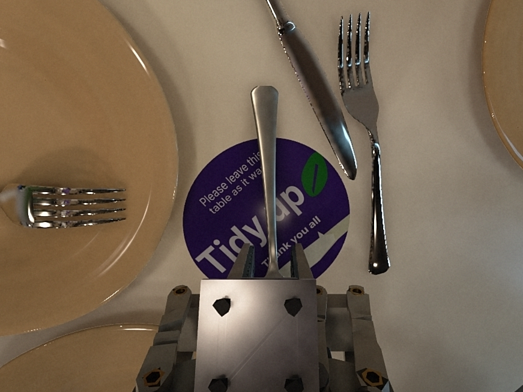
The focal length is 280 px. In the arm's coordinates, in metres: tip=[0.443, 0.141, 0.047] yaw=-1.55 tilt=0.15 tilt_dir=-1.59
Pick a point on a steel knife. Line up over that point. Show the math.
Steel knife: pixel (338, 130)
Spot straight below the gripper: (271, 256)
Offset right in the picture ≈ 0.052 m
Offset up in the picture ≈ 0.084 m
Picture right, in the arm's axes = (cos(yaw), sin(yaw)) = (cos(-1.55), sin(-1.55)) = (0.021, -1.000)
Picture up, in the arm's axes = (-sin(yaw), cos(yaw)) = (1.000, 0.021)
Move = offset right × picture right + offset up × picture up = 0.052 × (0.021, -1.000) + 0.084 × (1.000, 0.021) = (0.085, -0.050) m
Target = tip + move = (0.443, 0.141) + (0.085, -0.050) = (0.528, 0.091) m
Distance to move = √(0.085² + (-0.050)²) = 0.099 m
Already lined up (within 0.02 m)? 0.099 ≥ 0.02, so no
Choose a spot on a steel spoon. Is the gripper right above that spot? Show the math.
Steel spoon: pixel (260, 97)
Spot straight below the gripper: (271, 256)
Offset right in the picture ≈ -0.005 m
Offset up in the picture ≈ 0.106 m
Picture right, in the arm's axes = (cos(yaw), sin(yaw)) = (cos(-1.55), sin(-1.55)) = (0.021, -1.000)
Picture up, in the arm's axes = (-sin(yaw), cos(yaw)) = (1.000, 0.021)
Move = offset right × picture right + offset up × picture up = -0.005 × (0.021, -1.000) + 0.106 × (1.000, 0.021) = (0.106, 0.007) m
Target = tip + move = (0.443, 0.141) + (0.106, 0.007) = (0.549, 0.148) m
Distance to move = √(0.106² + 0.007²) = 0.106 m
Lined up (within 0.02 m)? 0.106 ≥ 0.02, so no
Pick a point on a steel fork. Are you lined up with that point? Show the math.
Steel fork: pixel (357, 103)
Spot straight below the gripper: (271, 256)
Offset right in the picture ≈ 0.063 m
Offset up in the picture ≈ 0.103 m
Picture right, in the arm's axes = (cos(yaw), sin(yaw)) = (cos(-1.55), sin(-1.55)) = (0.021, -1.000)
Picture up, in the arm's axes = (-sin(yaw), cos(yaw)) = (1.000, 0.021)
Move = offset right × picture right + offset up × picture up = 0.063 × (0.021, -1.000) + 0.103 × (1.000, 0.021) = (0.104, -0.061) m
Target = tip + move = (0.443, 0.141) + (0.104, -0.061) = (0.547, 0.080) m
Distance to move = √(0.104² + (-0.061)²) = 0.121 m
Lined up (within 0.02 m)? 0.121 ≥ 0.02, so no
